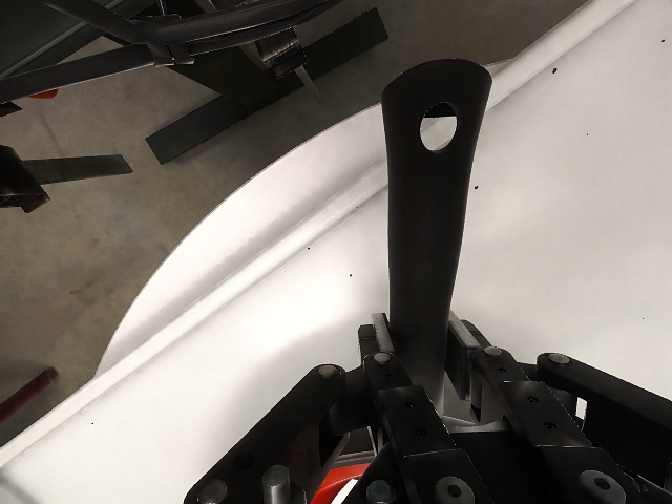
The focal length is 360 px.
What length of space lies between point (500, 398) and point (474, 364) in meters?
0.03

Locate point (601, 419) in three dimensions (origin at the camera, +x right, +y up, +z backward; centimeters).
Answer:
(7.3, -4.6, -9.9)

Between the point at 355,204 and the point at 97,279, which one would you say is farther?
the point at 97,279

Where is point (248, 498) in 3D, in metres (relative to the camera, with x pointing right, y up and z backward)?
(-0.018, -0.050, -0.074)

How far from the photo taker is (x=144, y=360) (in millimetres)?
257

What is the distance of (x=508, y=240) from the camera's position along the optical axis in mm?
258

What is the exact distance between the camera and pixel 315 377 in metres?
0.11

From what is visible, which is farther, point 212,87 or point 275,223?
point 212,87

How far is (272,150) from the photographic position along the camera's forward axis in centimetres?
93.2

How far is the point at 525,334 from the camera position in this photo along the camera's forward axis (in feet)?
0.92

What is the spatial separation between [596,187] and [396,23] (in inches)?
30.78

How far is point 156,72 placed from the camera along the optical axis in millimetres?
881

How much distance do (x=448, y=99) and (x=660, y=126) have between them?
23.6 centimetres

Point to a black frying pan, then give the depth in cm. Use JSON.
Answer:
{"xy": [421, 293], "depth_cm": 12.5}

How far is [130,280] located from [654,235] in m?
1.13

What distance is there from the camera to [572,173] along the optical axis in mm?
245

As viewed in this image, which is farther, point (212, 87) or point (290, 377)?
point (212, 87)

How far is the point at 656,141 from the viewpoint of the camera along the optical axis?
23.9 centimetres
